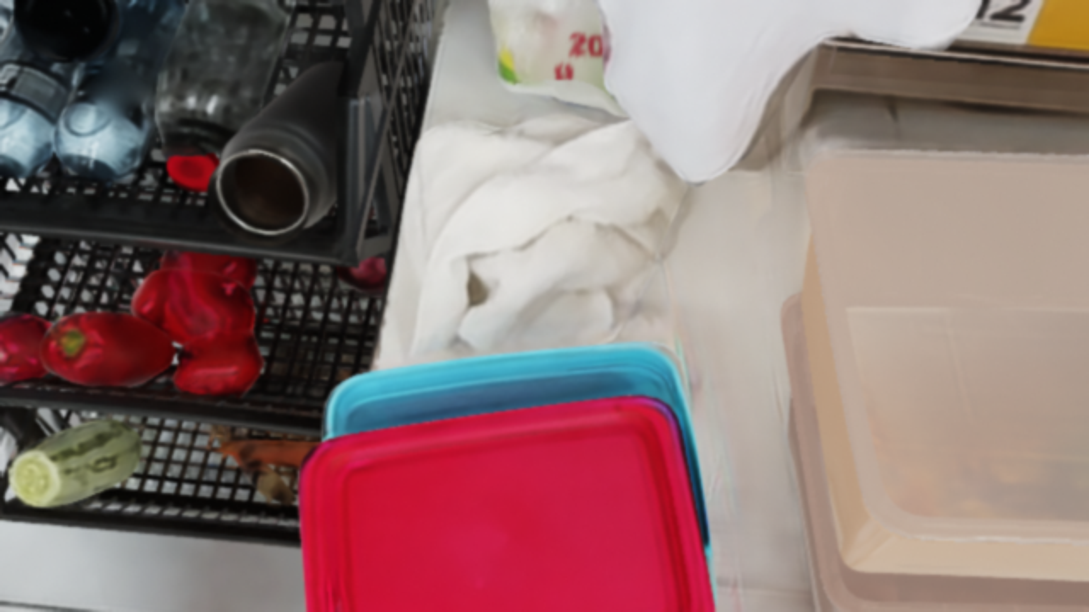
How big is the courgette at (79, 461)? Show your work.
True size ≈ 13.0 cm
Edges: (10, 485), (141, 441)
Size in pixels = √((141 - 10)² + (485 - 441)²) = 138 px
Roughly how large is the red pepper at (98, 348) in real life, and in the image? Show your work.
True size ≈ 10.8 cm
Edges: (39, 346), (176, 351)
Size in pixels = √((176 - 39)² + (351 - 346)²) = 137 px
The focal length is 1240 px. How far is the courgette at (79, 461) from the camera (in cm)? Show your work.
Distance from the camera = focal length · true size / size in pixels = 1240 · 13.0 / 138 = 116.8 cm
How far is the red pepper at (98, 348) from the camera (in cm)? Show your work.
Distance from the camera = focal length · true size / size in pixels = 1240 · 10.8 / 137 = 97.8 cm
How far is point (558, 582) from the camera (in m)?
0.470
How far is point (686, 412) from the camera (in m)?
0.517
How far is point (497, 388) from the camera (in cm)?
54.4
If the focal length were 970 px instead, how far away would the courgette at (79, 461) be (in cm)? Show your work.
Distance from the camera = focal length · true size / size in pixels = 970 · 13.0 / 138 = 91.4 cm
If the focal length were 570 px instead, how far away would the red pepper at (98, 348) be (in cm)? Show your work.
Distance from the camera = focal length · true size / size in pixels = 570 · 10.8 / 137 = 44.9 cm
